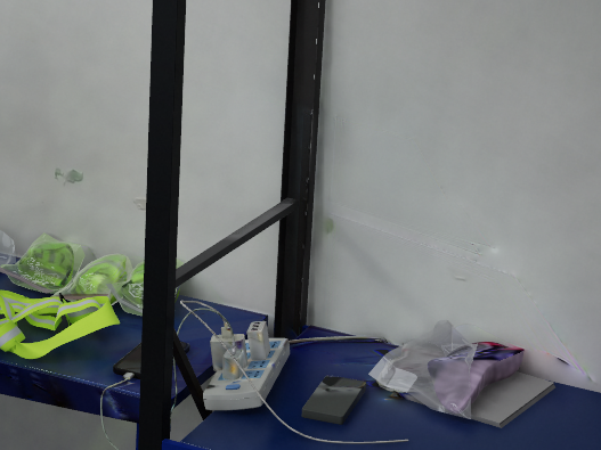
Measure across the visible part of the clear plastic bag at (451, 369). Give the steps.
Physical size ≈ 24.7 cm
Edges: (396, 348), (536, 401)
Size in the image = √((536 − 396)² + (401 − 348)²) = 150 px
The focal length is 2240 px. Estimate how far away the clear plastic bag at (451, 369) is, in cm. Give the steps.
Distance = focal length × physical size / size in the image = 2240 × 24.7 / 150 = 368.9 cm
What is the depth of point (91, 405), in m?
3.66
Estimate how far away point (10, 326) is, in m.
3.75
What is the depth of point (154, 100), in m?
3.30
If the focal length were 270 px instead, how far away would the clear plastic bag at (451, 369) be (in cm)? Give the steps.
Distance = focal length × physical size / size in the image = 270 × 24.7 / 150 = 44.5 cm
